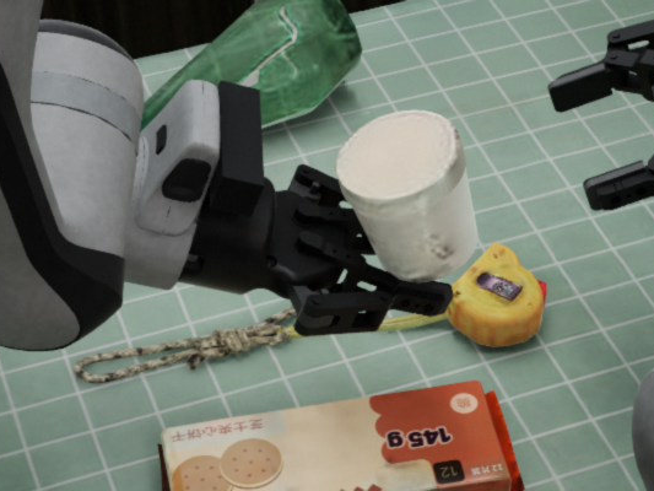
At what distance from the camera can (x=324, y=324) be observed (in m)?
1.041

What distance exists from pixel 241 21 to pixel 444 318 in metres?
0.319

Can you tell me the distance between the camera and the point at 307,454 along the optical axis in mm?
1136

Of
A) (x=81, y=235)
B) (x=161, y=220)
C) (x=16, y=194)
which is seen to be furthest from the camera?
(x=161, y=220)

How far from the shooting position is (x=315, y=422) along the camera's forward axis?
1.156 m

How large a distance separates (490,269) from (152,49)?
0.789m

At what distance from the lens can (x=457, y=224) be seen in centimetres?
104.1

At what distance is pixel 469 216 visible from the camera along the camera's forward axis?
41.45 inches

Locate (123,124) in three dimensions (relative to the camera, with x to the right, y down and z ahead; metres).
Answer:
(-0.110, -0.065, 0.934)

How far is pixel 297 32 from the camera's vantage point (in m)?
1.401

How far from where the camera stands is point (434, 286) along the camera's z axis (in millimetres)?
1081

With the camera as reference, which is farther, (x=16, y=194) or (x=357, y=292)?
(x=357, y=292)

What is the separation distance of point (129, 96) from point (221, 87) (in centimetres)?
10.8

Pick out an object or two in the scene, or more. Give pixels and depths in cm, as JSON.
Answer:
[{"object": "yellow tape measure", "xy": [495, 301], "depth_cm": 125.3}, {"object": "white cylindrical container", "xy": [426, 251], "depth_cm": 104.3}]

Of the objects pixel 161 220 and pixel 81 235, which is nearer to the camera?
pixel 81 235

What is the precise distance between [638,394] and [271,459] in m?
0.425

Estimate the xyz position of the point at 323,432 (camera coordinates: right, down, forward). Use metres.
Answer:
(-0.002, 0.125, 1.150)

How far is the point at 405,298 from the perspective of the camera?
1.074m
